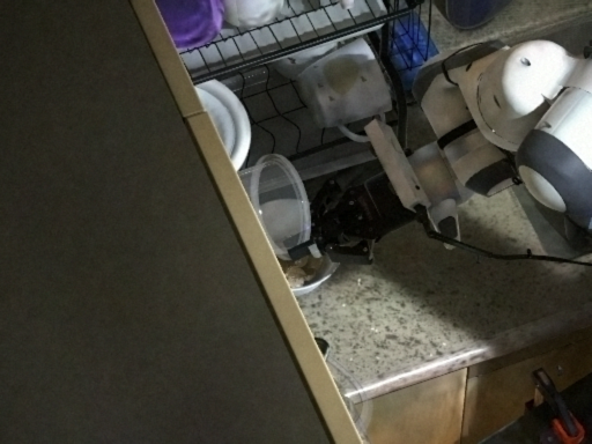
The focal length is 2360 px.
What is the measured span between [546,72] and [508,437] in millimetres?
657

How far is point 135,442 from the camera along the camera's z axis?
4.910 feet

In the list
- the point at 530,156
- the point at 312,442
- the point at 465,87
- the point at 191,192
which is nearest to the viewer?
the point at 312,442

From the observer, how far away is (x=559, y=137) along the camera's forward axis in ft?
8.193

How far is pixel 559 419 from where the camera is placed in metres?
3.048

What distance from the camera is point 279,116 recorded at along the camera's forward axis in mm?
3300

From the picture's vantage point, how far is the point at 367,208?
301.1 centimetres

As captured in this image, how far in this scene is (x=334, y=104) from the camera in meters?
3.186

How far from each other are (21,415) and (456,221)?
5.062 ft

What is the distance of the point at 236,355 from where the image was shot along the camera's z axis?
5.027 ft

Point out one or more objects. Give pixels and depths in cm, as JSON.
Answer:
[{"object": "mug", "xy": [334, 98], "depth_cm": 318.3}, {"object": "cabinet door", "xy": [154, 19], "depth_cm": 169.6}]

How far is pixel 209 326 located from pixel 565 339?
1742mm

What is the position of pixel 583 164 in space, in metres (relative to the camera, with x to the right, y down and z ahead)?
(0.302, -0.060, 2.486)

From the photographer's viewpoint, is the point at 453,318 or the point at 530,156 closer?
the point at 530,156

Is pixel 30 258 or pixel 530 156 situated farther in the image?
pixel 530 156

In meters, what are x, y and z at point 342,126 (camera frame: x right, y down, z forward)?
(0.063, -0.129, 3.200)

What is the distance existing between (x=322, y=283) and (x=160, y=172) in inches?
62.03

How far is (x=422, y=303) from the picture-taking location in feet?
10.377
